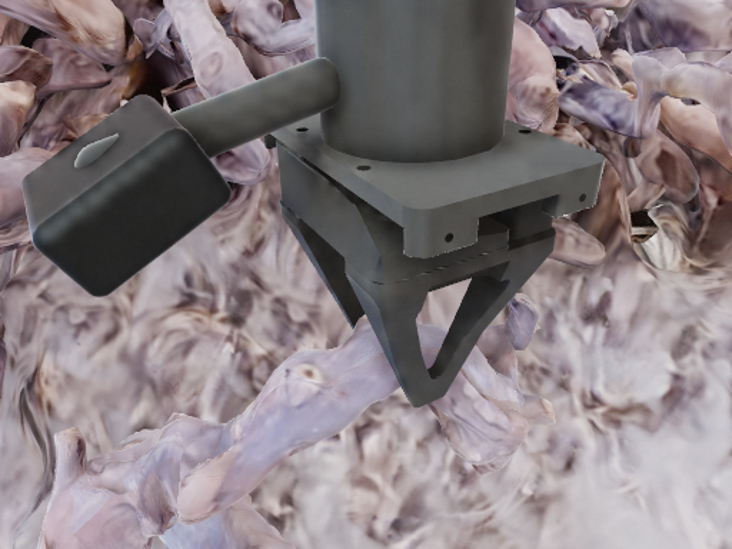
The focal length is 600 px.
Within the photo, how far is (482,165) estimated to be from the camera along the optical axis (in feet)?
0.53

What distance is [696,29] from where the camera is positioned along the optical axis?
19.06 inches

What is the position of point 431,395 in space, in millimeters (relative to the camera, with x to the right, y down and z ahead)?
(24, 45, 223)

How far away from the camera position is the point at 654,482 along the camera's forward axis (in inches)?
14.75

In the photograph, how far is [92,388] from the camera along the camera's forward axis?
0.41 m

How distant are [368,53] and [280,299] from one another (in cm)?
31.0

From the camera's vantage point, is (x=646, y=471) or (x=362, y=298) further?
(x=646, y=471)

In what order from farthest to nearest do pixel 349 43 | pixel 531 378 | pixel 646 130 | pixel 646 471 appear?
1. pixel 531 378
2. pixel 646 130
3. pixel 646 471
4. pixel 349 43

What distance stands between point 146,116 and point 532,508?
33.6cm

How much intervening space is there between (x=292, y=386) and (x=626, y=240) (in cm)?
31.4

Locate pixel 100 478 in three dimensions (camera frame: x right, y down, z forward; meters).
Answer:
(-0.102, 0.078, 0.229)

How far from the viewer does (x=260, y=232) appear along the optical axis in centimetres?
45.1

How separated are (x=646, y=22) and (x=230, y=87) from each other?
1.295ft

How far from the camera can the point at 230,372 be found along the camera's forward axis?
42.8 cm

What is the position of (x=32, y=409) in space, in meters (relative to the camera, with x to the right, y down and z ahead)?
(-0.227, 0.092, 0.405)

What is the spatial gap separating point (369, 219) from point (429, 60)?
0.146 ft

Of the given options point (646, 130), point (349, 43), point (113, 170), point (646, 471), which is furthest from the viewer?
point (646, 130)

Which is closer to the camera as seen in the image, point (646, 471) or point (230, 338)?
point (646, 471)

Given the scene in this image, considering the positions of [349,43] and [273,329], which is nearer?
[349,43]

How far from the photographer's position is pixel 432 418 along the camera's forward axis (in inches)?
16.85

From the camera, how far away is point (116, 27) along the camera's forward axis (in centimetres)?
38.6

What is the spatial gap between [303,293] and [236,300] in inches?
1.95

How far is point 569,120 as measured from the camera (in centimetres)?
47.7
